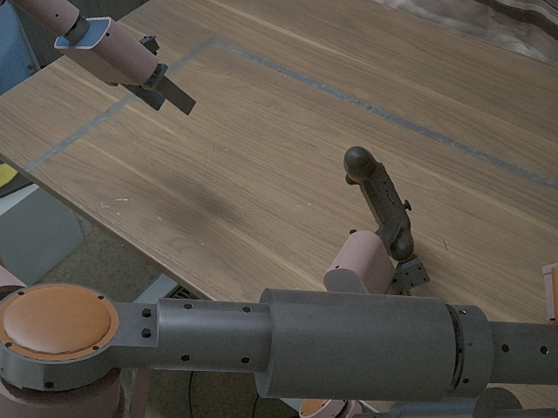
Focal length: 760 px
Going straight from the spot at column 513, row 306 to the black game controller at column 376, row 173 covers 265 mm.
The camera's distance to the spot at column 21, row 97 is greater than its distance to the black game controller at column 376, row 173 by 461 mm.
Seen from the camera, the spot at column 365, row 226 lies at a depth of 1158 mm.
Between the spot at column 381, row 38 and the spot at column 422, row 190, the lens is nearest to the spot at column 422, row 190.
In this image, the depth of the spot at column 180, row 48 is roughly 1517 mm.
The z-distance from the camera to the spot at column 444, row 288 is 1068 mm.
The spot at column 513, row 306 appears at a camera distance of 1039 mm.
